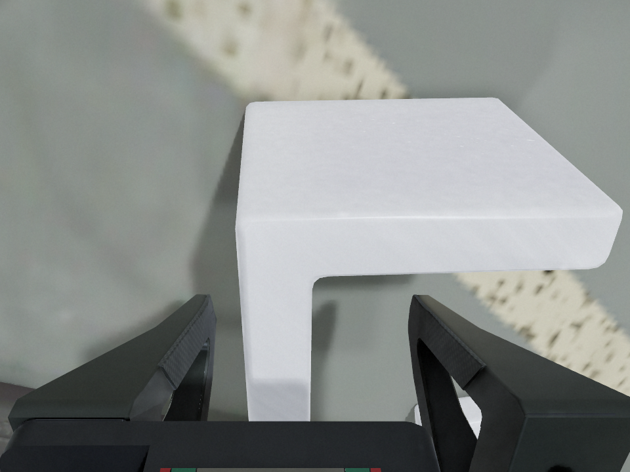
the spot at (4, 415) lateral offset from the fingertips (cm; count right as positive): -13.3
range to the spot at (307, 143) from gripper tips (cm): 5.0
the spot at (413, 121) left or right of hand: right
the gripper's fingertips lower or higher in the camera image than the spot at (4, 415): higher
